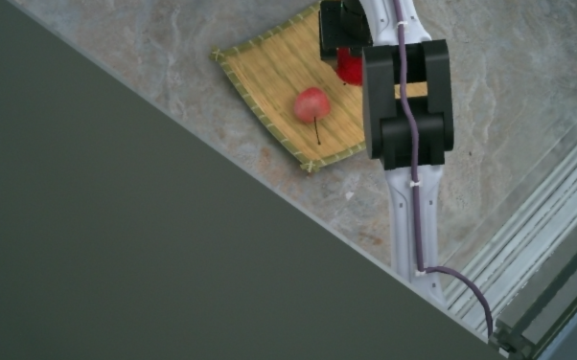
Input: What depth does the camera see the small pinkish-red fruit at pixel x=310, y=101 at?
A) 3.01 meters B) 1.42 meters
Output: A
Input: Report the depth value at pixel x=192, y=120.
A) 1.91 meters B) 1.20 meters C) 3.05 meters D) 0.75 meters
Output: C
Input: If you measured from the camera, would pixel x=1, y=177 or pixel x=283, y=160 be closer?
A) pixel x=1, y=177 B) pixel x=283, y=160
Output: A
Input: Estimate the true distance between pixel x=532, y=208 and pixel x=283, y=160.
A) 0.60 meters B) 0.31 meters C) 0.08 meters D) 0.16 meters
Output: B
Input: i need the depth for pixel x=204, y=248
A) 0.95 meters B) 2.07 meters
Output: B
Input: What's the z-distance of pixel x=532, y=208 from the camera?
A) 5.17 meters B) 3.00 meters C) 15.33 meters D) 8.90 meters
Output: B
Input: Pixel x=535, y=308 is it farther from camera than pixel x=348, y=195?
A) No B) Yes
Output: A
Input: Estimate the distance that separates the small pinkish-red fruit at pixel x=310, y=101 and pixel x=192, y=120.
A) 0.07 meters B) 0.15 meters
Output: B
